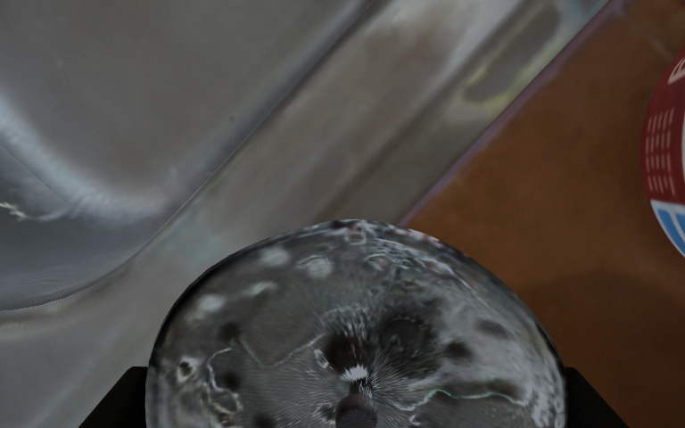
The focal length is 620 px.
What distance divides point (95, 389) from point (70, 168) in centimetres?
17.6

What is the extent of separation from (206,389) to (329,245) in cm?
3.9

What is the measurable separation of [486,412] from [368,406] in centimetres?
2.4

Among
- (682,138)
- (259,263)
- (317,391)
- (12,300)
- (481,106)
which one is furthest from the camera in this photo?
(12,300)

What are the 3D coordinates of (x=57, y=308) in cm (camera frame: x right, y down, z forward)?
(-9.1, 3.0, 19.8)

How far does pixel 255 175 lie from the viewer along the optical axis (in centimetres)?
19.4

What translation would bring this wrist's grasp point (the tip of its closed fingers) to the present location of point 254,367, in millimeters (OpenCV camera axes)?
(-19, -2, 3)

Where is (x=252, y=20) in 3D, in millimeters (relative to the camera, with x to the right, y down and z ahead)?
(-49, -105, 336)

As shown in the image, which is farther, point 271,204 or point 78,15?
point 78,15

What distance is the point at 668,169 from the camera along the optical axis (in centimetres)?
16.2

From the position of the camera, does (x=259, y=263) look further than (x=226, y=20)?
No

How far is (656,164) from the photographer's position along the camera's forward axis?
17.0 cm

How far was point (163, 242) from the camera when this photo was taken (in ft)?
0.644

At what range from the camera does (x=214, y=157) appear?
1.099 ft

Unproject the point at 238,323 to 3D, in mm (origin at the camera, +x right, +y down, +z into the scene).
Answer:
(-19, 20, 113)

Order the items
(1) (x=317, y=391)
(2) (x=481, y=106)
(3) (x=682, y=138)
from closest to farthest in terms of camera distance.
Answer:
1. (1) (x=317, y=391)
2. (3) (x=682, y=138)
3. (2) (x=481, y=106)

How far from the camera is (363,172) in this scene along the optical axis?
18.5 centimetres

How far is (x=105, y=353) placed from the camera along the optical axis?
0.197 meters

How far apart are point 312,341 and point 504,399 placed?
0.038 m

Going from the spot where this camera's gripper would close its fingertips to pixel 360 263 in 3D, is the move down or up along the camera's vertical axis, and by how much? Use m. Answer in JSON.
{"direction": "up", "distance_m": 0.023}

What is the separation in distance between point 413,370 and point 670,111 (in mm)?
100

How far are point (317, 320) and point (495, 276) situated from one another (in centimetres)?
3.6

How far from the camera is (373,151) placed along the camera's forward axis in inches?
7.36

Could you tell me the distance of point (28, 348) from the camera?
0.646 ft

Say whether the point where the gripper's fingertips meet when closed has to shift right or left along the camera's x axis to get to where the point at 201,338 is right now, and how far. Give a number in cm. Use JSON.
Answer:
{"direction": "left", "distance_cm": 2.7}

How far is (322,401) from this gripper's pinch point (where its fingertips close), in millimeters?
11

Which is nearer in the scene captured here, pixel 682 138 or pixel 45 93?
pixel 682 138
